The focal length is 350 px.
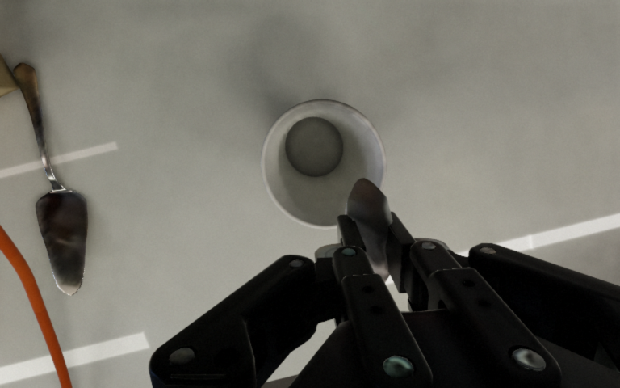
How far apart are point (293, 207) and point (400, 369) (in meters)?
0.199

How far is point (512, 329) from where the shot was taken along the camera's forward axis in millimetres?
76

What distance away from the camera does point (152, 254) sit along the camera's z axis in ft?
1.218

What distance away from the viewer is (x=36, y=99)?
324 millimetres

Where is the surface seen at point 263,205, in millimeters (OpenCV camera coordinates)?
(-48, 12, 365)

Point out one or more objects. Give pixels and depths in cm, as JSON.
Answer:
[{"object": "paper cup", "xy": [316, 172], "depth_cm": 35.3}, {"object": "metal serving utensil", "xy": [70, 227], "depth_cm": 34.8}]

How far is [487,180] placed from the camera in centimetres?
37.2

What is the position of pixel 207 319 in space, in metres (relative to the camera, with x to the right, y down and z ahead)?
(-0.026, 0.032, 0.090)

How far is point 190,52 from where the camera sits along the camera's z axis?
32.5cm

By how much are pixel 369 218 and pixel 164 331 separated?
340mm

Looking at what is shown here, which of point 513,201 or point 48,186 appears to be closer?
point 48,186

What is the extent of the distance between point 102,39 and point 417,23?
29.1 cm

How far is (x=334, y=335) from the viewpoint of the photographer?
0.088m

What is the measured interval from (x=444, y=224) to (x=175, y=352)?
0.351 meters

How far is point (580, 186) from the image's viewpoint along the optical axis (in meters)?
0.380

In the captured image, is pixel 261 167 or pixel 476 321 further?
pixel 261 167

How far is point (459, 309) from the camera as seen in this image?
0.279ft

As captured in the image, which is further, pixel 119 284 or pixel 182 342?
pixel 119 284
